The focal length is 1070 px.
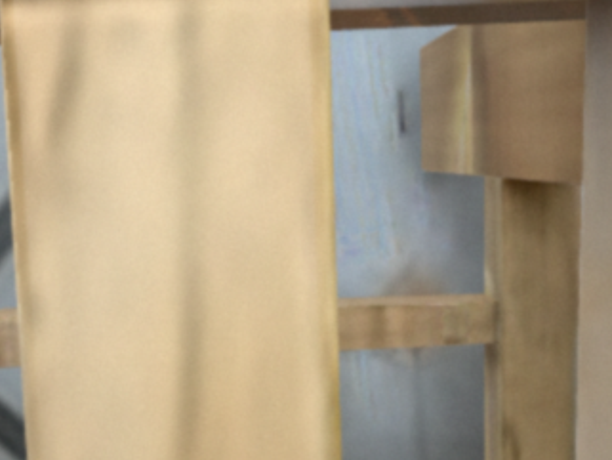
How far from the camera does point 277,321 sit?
0.268ft

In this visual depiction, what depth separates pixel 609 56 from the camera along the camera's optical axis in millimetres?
97

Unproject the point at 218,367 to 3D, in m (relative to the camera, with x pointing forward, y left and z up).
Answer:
(0.082, 0.007, -0.011)

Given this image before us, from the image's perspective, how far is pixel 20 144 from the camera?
0.08 m

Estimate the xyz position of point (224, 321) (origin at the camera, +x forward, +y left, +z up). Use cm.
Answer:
(8.2, 0.6, -0.7)

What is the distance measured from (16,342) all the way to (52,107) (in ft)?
1.00

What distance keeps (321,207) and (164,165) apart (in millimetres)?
12

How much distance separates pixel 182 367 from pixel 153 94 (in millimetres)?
21

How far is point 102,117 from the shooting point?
8.0 centimetres

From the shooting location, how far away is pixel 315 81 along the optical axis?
81 millimetres

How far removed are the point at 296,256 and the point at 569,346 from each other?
1.012 ft

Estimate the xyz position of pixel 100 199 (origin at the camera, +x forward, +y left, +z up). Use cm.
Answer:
(8.1, 1.6, 0.2)

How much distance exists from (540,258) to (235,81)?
303mm

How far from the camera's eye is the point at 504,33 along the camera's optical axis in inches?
13.65

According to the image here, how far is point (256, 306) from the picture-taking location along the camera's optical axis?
8.2 cm

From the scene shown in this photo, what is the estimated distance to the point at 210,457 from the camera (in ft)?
0.27

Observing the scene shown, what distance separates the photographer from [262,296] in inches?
3.21
